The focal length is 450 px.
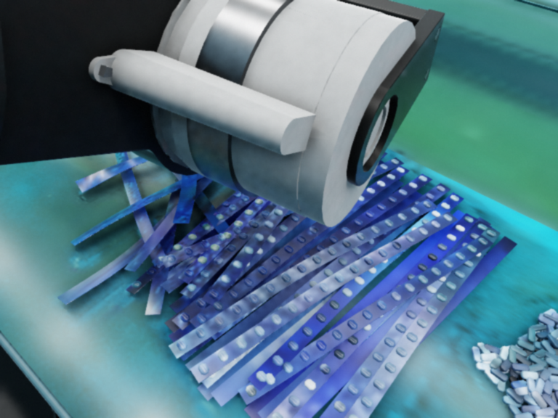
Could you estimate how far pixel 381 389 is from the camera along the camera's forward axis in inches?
8.55

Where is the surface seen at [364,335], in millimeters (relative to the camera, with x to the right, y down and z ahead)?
(45, 67, 238)

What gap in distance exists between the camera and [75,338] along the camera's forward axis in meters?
0.238

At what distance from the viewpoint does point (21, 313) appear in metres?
0.247

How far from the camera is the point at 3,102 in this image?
0.266ft

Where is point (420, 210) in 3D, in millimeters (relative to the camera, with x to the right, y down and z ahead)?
(92, 1, 295)

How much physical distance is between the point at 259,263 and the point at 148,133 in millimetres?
128

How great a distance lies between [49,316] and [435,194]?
0.822ft

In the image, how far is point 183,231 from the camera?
290 mm

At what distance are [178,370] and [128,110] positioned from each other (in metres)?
0.137

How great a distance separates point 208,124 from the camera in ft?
0.417

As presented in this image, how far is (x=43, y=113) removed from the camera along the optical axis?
0.404 feet

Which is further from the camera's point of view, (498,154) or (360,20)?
(498,154)

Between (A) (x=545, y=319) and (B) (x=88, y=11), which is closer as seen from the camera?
(B) (x=88, y=11)

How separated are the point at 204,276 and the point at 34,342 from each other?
93 millimetres

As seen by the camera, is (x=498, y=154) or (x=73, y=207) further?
(x=498, y=154)

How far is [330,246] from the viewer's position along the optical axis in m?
0.269

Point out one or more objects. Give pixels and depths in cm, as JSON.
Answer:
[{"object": "purple-blue strip", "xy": [155, 234], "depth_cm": 27.5}, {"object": "lavender-blue strip", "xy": [99, 277], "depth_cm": 25.9}, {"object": "blue strip", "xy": [251, 303], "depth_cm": 24.2}]
